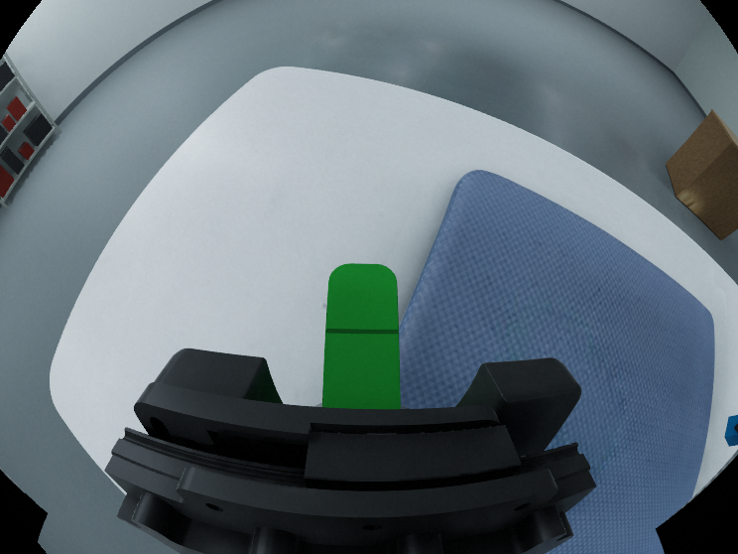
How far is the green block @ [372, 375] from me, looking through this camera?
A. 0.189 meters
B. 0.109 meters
B.
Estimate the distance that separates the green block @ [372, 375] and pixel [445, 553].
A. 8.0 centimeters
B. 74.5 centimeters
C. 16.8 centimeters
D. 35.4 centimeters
A.
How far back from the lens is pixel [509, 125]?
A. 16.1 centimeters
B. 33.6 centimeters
B.
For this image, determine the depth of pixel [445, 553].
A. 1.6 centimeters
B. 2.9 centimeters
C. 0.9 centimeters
B.
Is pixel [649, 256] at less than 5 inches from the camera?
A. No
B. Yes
A.
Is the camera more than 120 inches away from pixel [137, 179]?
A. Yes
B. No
B.
